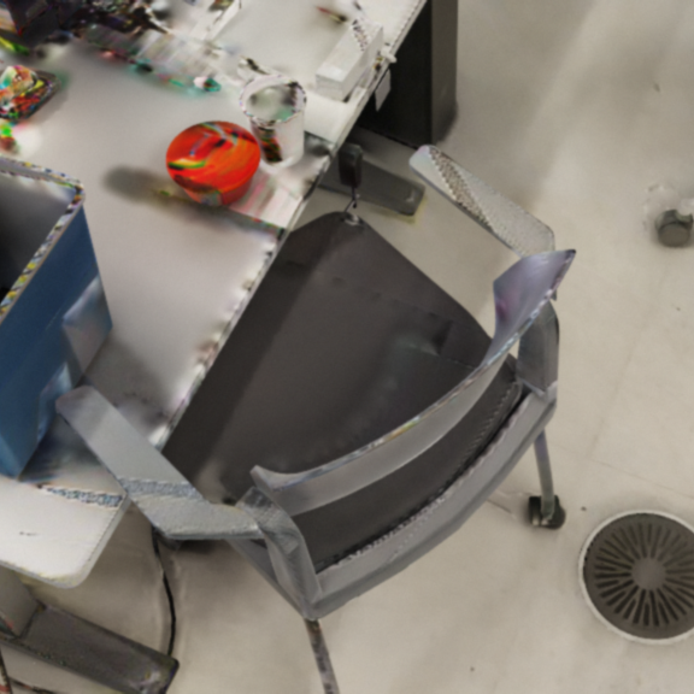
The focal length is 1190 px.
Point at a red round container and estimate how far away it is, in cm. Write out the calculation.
Position in the image: (206, 150)
Edge pixels: (185, 130), (246, 191)
Size in the image = √((246 - 185)² + (191 - 130)²) = 86 px
Real size ≈ 12.7 cm
Depth = focal length × real size / size in the image = 1190 × 12.7 / 86 = 175.7 cm
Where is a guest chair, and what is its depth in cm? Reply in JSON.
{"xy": [352, 387], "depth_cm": 167.0}
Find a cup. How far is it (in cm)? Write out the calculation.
Position in the image: (263, 96)
Edge pixels: (273, 74), (273, 165)
Size in the image = 165 - 74 = 91 px
Real size ≈ 13.3 cm
Depth = focal length × real size / size in the image = 1190 × 13.3 / 91 = 173.9 cm
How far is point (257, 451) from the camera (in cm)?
161.4
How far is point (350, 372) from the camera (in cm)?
168.2
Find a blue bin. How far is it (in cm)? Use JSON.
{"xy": [6, 340], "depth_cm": 132.8}
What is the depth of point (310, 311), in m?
1.736
